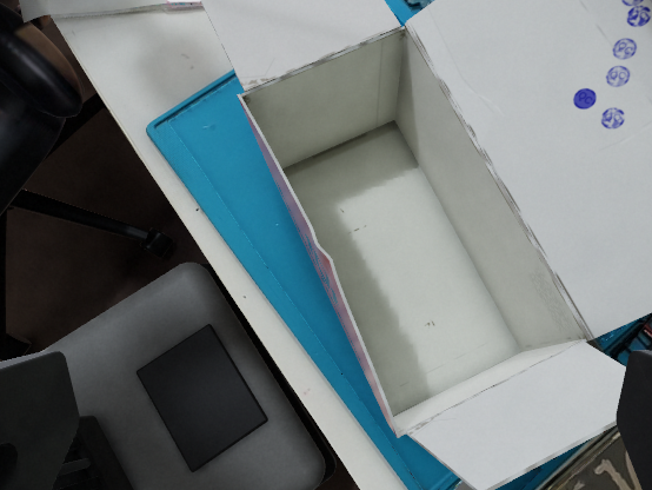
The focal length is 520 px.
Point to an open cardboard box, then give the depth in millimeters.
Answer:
(543, 193), 223 millimeters

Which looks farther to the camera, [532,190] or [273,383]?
[273,383]

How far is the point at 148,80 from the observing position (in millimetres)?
374

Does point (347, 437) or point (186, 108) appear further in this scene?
point (186, 108)

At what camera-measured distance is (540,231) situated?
222 millimetres

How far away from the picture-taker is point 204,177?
1.138 feet

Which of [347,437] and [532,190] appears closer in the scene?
[532,190]

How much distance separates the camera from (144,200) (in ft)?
3.986

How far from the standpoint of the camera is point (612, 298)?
20.8 centimetres

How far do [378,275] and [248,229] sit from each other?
3.49 inches

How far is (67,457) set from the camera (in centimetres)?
78.8

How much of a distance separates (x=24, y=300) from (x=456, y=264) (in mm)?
1131

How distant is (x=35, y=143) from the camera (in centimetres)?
83.8

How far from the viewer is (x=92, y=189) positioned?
123.2 cm

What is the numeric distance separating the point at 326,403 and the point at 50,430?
0.789 ft

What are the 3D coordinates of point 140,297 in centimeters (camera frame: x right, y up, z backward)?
(-33.3, -9.5, -96.0)

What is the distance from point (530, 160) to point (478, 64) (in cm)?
5.3

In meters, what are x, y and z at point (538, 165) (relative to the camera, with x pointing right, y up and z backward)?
(0.095, 0.035, -0.225)
